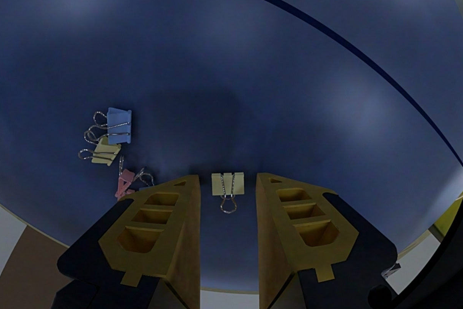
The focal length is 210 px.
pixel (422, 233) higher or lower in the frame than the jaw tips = lower
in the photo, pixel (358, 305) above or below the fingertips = below
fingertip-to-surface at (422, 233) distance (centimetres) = 33.0
